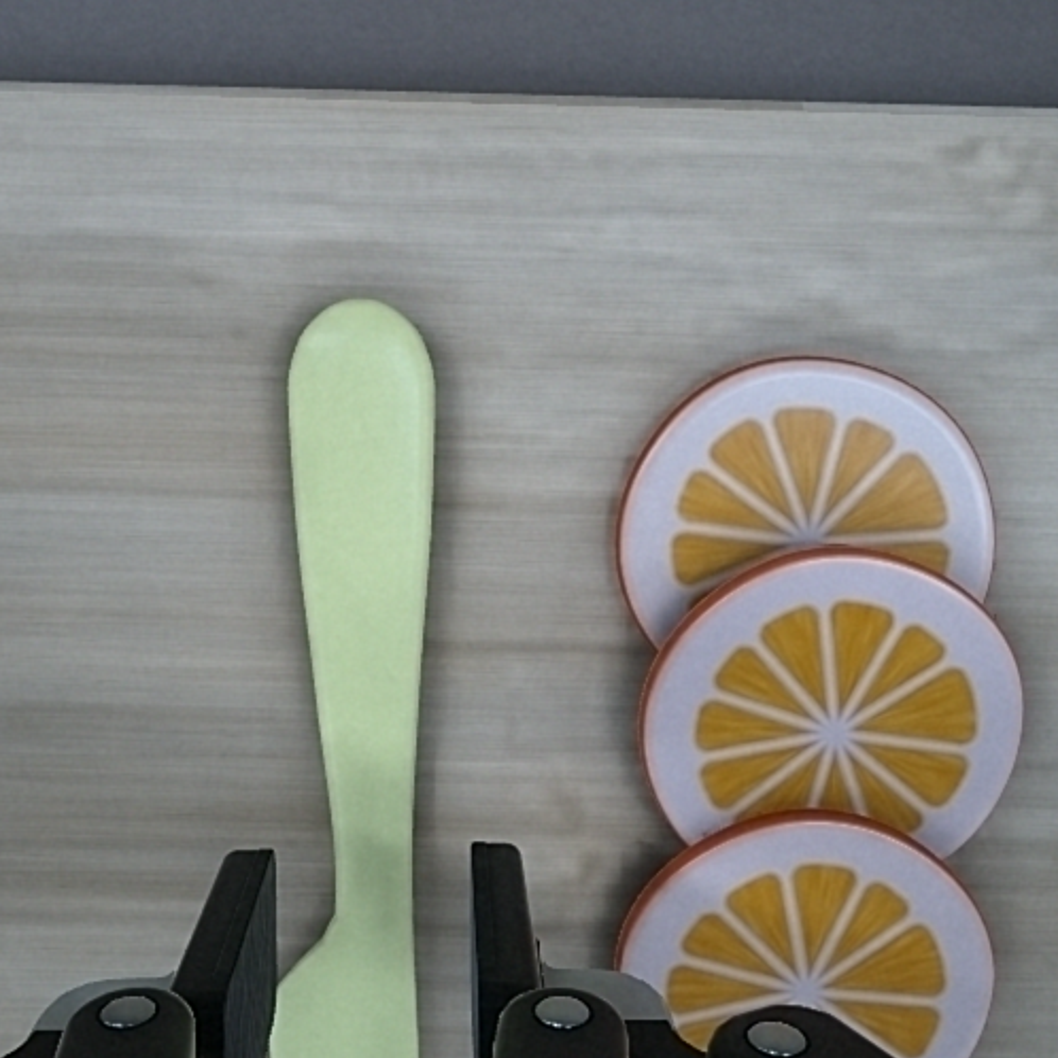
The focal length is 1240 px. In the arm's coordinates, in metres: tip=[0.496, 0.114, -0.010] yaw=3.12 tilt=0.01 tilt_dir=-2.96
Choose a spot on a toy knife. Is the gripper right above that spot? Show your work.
Toy knife: pixel (360, 1044)
Spot straight below the gripper: (382, 841)
Offset right in the image ~ -0.003 m
Offset up in the image ~ -0.032 m
Image right, in the arm's axes = (cos(yaw), sin(yaw)) = (cos(3.12), sin(3.12)) = (-1.000, 0.022)
Image up, in the arm's axes = (-sin(yaw), cos(yaw)) = (-0.022, -1.000)
Move = offset right * image right + offset up * image up = -0.003 * (-1.000, 0.022) + (-0.032) * (-0.022, -1.000) = (0.004, 0.032) m
Goal = tip + move = (0.496, 0.114) + (0.004, 0.032) = (0.500, 0.146) m
Length of the move = sqrt(0.004**2 + 0.032**2) = 0.032 m
Lined up (within 0.02 m)? 0.032 >= 0.02, so no
